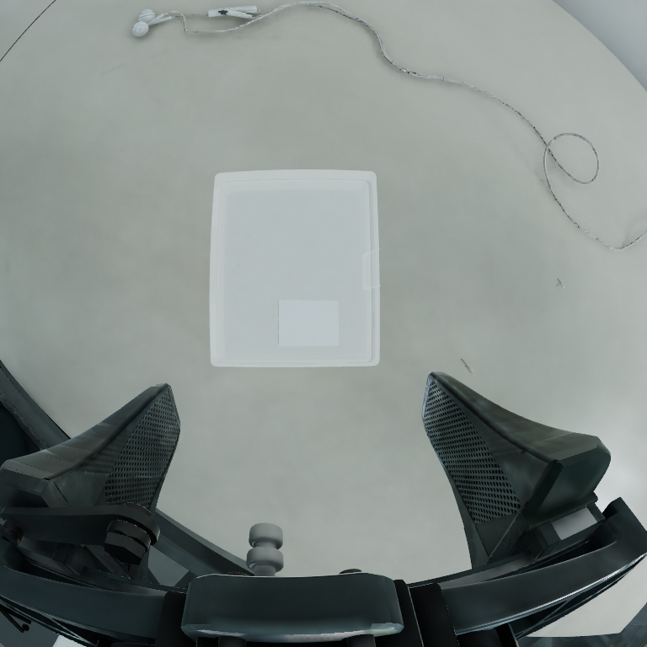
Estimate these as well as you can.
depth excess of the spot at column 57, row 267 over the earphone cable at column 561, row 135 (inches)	1.0
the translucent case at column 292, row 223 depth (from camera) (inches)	6.6
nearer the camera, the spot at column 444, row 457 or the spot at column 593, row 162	spot at column 444, row 457
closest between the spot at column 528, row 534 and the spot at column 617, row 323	spot at column 528, row 534
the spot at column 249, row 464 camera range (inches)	8.0
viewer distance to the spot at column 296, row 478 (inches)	8.0
